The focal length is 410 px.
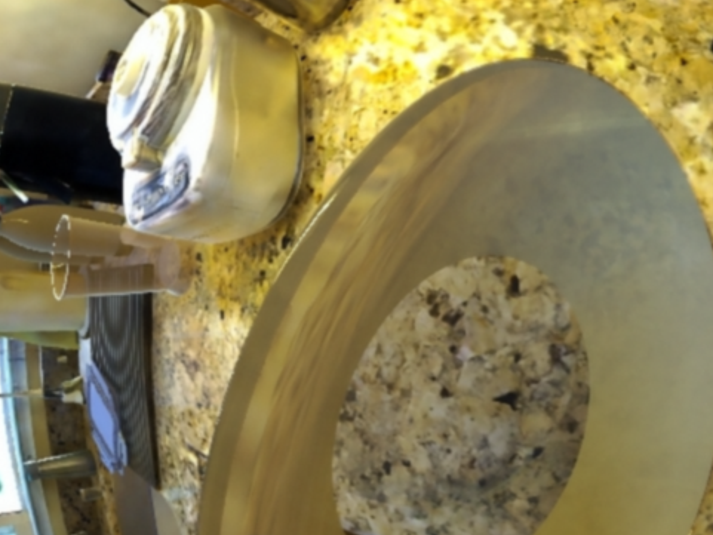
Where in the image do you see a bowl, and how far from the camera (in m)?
[565, 448], 0.214 m

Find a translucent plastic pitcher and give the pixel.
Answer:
(74,260)

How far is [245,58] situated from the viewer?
0.333 m

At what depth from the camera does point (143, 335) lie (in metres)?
0.584

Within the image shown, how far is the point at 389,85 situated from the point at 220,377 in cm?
38.9

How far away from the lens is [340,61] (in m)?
0.397

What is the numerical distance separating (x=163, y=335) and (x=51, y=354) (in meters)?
0.539

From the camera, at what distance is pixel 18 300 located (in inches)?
25.61

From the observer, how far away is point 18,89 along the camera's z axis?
1.237 feet

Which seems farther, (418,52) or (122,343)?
(122,343)

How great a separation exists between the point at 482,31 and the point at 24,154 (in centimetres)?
54.4

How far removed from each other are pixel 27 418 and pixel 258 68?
1005 mm

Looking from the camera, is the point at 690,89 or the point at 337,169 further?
the point at 337,169

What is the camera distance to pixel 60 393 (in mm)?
758

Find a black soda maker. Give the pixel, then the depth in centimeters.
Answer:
[37,143], 40.3 centimeters

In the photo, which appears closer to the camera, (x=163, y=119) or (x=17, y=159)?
(x=163, y=119)

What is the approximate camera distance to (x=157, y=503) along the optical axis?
0.899 m

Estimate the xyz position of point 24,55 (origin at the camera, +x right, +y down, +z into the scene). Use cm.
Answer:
(-58.6, -39.3, 49.0)

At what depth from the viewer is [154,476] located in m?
0.571

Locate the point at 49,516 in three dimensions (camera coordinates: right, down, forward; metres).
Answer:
(-0.834, 0.667, 0.736)
